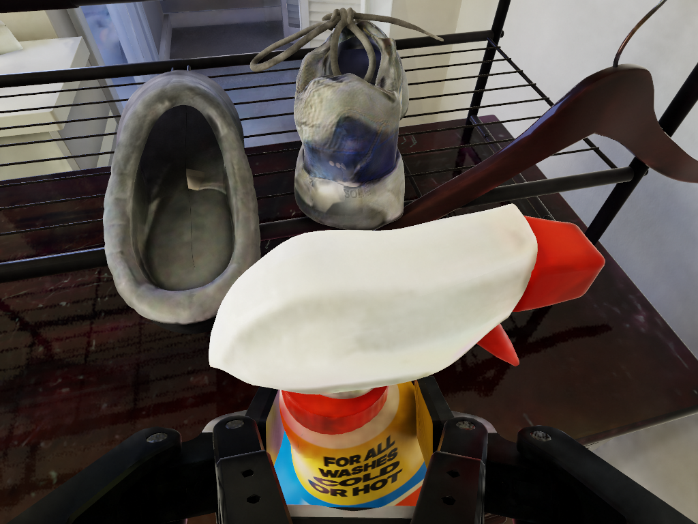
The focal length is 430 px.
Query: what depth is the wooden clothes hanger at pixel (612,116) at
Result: Roughly 0.297 metres from the viewpoint.
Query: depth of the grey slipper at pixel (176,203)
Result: Depth: 0.308 metres.
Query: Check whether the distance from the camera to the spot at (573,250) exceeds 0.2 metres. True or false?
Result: false
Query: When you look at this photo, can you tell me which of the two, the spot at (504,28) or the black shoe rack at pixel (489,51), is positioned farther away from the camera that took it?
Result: The spot at (504,28), by depth.
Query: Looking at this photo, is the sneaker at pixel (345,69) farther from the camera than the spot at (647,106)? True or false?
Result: true
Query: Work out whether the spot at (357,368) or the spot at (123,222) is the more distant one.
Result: The spot at (123,222) sits farther back.
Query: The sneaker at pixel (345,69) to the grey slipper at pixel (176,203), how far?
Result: roughly 0.176 metres
